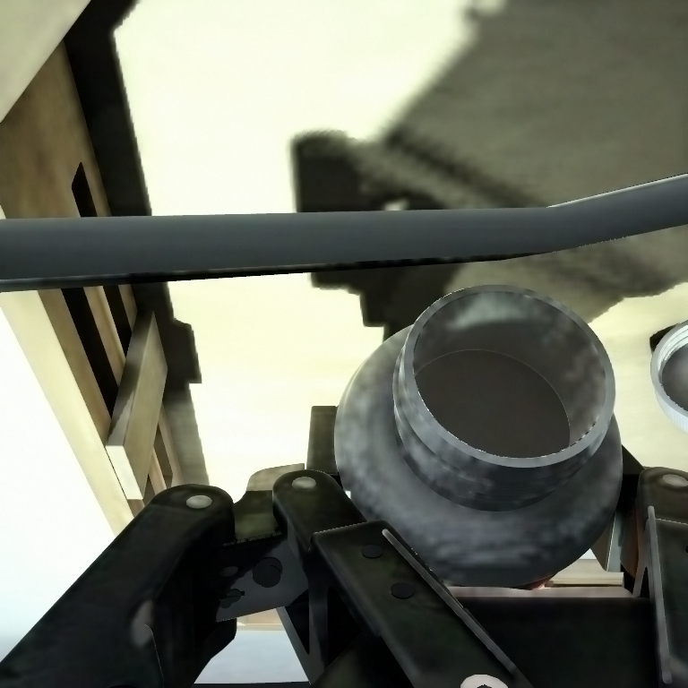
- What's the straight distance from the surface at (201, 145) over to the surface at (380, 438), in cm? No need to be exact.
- Roughly 9 cm.
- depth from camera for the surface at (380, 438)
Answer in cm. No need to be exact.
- About 13 cm from the camera.
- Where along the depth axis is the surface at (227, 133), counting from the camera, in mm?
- Close to 161 mm.
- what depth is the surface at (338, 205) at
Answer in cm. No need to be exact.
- Roughly 18 cm.
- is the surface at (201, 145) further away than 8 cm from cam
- Yes.
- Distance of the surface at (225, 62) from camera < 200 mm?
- Yes.
